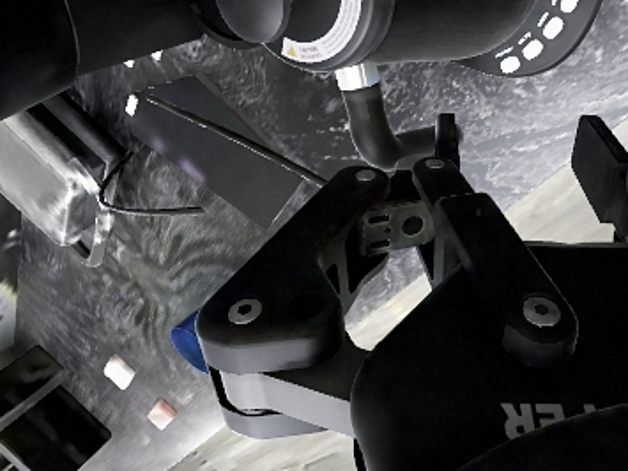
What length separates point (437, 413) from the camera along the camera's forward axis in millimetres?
68

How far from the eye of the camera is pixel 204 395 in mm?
1157

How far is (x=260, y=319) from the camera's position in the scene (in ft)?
0.279

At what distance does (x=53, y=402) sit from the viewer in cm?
173.7

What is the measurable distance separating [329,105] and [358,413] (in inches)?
17.19

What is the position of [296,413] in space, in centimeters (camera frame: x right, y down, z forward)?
(-0.1, 2.9, 8.9)

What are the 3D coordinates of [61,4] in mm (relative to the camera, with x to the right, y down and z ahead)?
(-132, -130, 281)

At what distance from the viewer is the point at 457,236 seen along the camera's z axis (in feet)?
0.287

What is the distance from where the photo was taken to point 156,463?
1.686 m

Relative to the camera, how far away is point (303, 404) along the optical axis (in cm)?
8.6

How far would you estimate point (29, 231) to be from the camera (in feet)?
3.875

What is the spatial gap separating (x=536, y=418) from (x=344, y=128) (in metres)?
0.445

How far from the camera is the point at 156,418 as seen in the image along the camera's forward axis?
136.6 cm

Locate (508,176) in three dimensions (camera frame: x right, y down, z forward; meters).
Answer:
(0.181, -0.054, 0.398)
